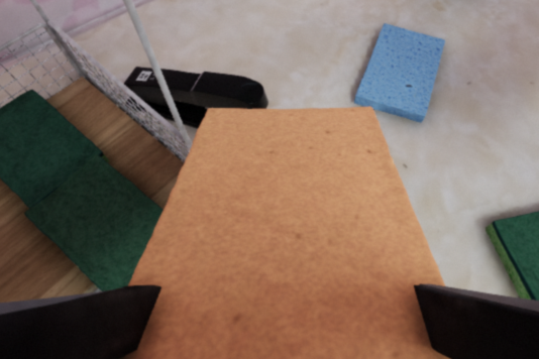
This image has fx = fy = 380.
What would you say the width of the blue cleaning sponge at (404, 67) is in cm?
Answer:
7.3 cm
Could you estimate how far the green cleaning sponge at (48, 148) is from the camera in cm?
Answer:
33.4 cm
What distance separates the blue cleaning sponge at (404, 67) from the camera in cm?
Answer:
41.5 cm
